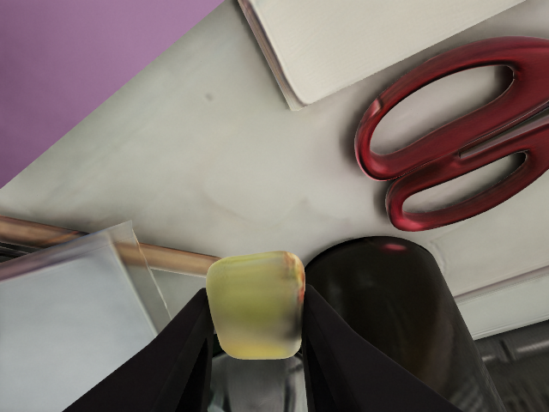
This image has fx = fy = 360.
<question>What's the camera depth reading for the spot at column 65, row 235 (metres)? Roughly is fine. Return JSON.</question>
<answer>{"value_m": 0.16}</answer>
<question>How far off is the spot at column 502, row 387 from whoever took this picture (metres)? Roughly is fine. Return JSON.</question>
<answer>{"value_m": 0.24}</answer>
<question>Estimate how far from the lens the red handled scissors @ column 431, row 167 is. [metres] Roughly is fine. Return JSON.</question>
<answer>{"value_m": 0.15}</answer>
